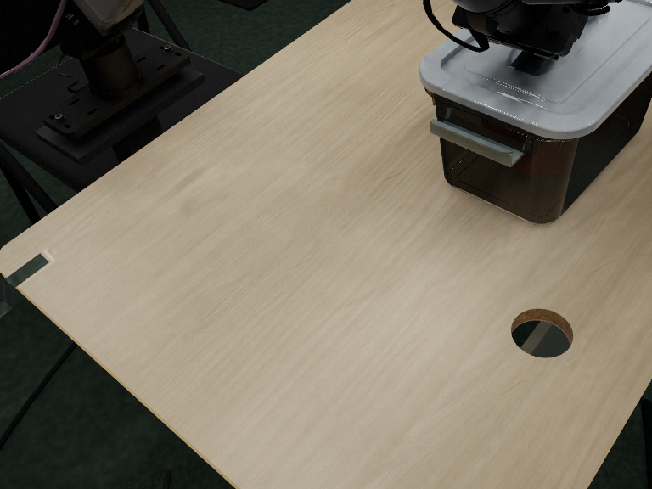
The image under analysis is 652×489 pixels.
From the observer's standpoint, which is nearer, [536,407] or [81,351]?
[536,407]

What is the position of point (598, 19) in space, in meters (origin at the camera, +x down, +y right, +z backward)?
(-0.212, 0.255, -0.614)

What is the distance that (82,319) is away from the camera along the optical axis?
24.64 inches

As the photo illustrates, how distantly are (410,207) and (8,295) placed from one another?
0.42m

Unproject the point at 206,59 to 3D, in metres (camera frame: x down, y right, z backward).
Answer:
(-0.343, -0.221, -1.214)

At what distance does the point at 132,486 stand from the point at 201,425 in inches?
27.48

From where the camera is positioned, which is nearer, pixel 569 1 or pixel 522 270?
pixel 569 1

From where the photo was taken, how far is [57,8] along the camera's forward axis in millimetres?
740

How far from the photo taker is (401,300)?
59.2 cm

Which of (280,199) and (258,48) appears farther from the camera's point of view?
(258,48)

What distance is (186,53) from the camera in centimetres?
87.5

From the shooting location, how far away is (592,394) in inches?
19.92

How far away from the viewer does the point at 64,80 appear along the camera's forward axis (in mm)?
1230

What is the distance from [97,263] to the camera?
2.213ft

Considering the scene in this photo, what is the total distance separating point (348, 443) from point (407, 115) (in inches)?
16.38

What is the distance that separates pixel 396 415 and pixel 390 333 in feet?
0.26

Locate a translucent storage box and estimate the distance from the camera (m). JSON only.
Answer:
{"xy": [492, 174], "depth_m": 0.615}

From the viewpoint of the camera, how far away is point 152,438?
3.901 ft
